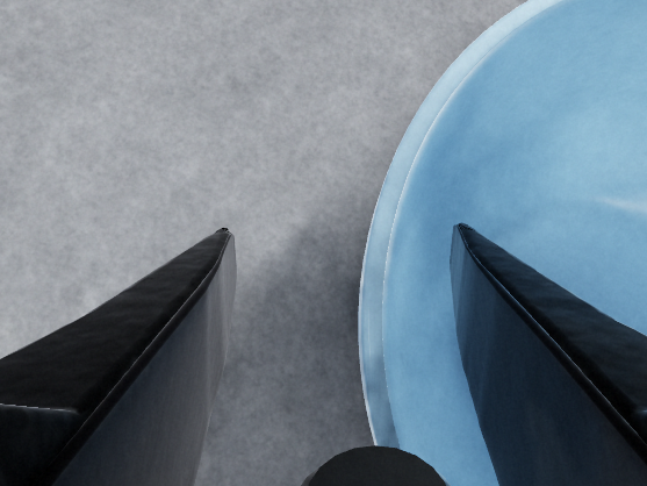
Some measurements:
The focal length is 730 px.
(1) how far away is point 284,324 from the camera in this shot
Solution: The depth is 15.5 centimeters.
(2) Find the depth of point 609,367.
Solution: Around 7.6 centimeters.
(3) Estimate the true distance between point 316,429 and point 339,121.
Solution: approx 6.6 centimeters
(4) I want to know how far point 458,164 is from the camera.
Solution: The camera is 14.2 centimeters from point 458,164.
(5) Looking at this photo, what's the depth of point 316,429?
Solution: Somewhere near 15.3 centimeters.
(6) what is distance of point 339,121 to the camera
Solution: It's roughly 16.3 centimeters from the lens.
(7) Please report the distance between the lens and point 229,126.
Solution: The camera is 16.0 centimeters from point 229,126.
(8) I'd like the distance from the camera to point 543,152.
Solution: About 15.3 centimeters from the camera.
